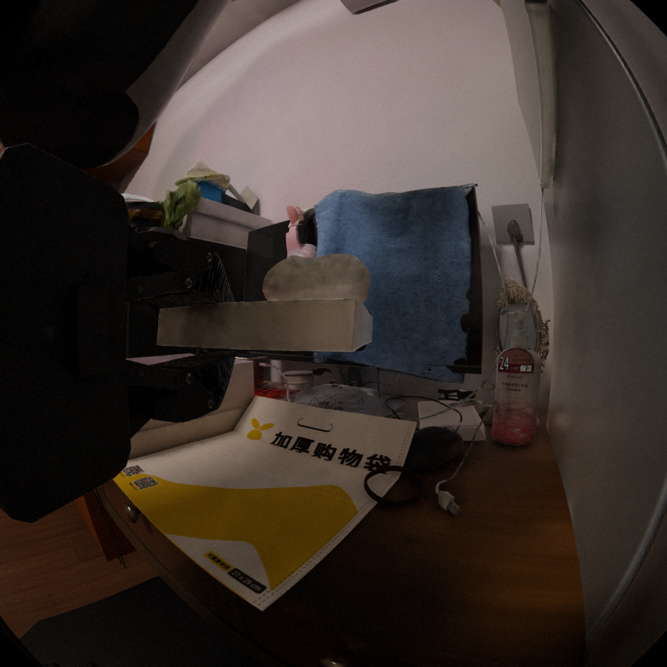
Q: what is distance of the black computer monitor at [476, 366] to the camera
A: Its depth is about 48.1 centimeters.
Q: Estimate how far from the lens the dark grey mouse at [432, 451] is.
A: The depth is 32.3 centimeters.
Q: The white yellow shopping bag at [262, 479] and the thick white book at [342, 333]: which one is nearer to the camera?
A: The thick white book is closer to the camera.
Q: Tell me the depth offset from pixel [424, 527] to the blue towel at [417, 318].
A: 32.2 centimeters farther.
Q: Hey, which is nearer the camera, the white usb cable at [447, 503] or pixel [468, 354]?
A: the white usb cable at [447, 503]
Q: How much more distant than pixel [342, 540] is pixel [416, 248]?
A: Pixel [416, 248] is 32.8 centimeters farther back.
Q: I'm trying to tell which is farther from the camera, pixel [435, 243] or pixel [297, 495].
A: Pixel [435, 243], I'd say.
Q: depth of pixel [136, 452]
A: Its depth is about 31.2 centimeters.
